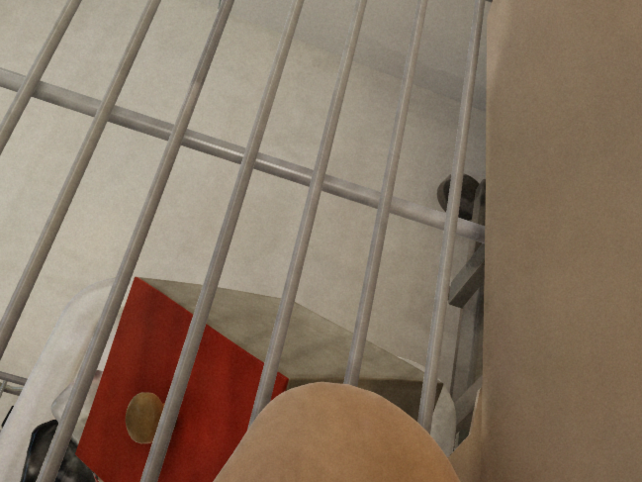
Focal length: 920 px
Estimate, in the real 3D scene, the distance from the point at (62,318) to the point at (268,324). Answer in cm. 28.9cm
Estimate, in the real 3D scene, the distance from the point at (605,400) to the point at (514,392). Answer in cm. 2.7cm
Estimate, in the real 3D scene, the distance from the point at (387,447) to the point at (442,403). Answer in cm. 54.5cm
